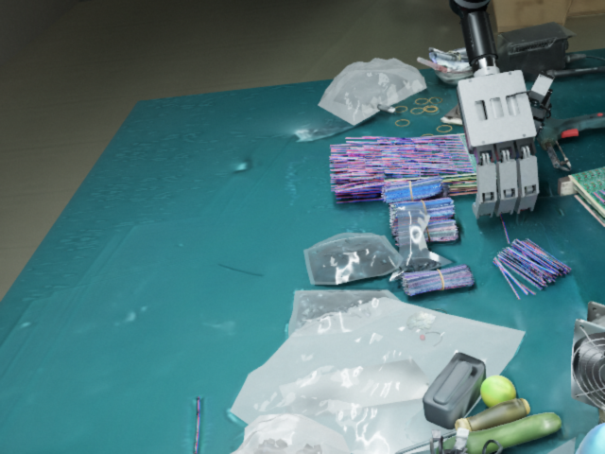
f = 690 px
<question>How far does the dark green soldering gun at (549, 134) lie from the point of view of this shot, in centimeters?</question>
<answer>135.2 cm</answer>
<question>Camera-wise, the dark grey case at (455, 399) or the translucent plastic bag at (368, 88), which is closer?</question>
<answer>the dark grey case</answer>
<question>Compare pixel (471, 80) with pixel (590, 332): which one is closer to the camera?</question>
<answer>pixel (590, 332)</answer>
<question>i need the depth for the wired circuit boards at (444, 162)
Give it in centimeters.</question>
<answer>127.5 cm</answer>
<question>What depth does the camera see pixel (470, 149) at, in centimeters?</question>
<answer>108.5 cm</answer>
